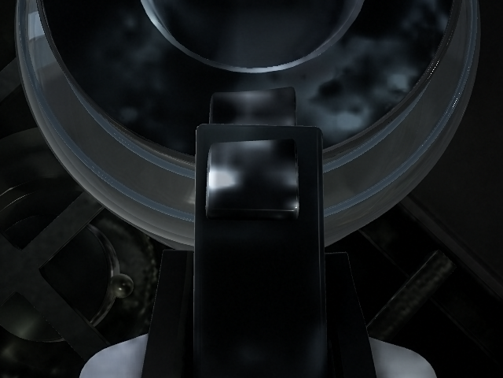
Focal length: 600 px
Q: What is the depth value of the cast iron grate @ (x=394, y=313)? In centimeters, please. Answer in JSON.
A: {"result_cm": 23.8}
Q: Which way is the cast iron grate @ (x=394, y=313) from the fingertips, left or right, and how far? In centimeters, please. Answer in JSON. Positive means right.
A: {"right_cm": 5.6}
